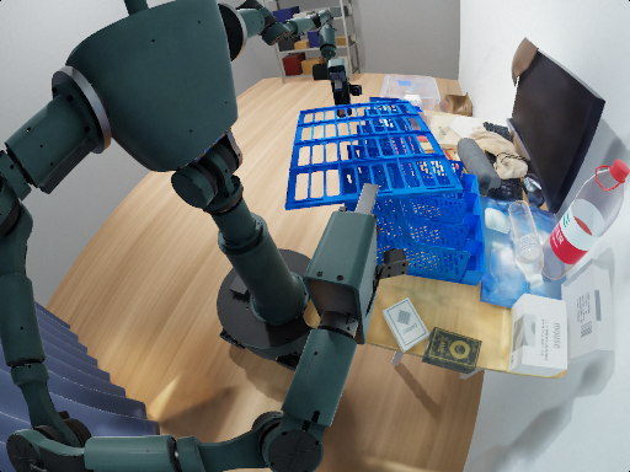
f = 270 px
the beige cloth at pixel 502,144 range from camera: 69.8 centimeters.
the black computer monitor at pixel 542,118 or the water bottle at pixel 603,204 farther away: The black computer monitor.
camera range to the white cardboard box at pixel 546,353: 32.7 centimeters.
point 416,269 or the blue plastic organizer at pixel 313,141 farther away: Point 416,269.
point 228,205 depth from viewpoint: 62.2 centimeters.
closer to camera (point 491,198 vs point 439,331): Point 439,331.
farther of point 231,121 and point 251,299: Point 251,299.
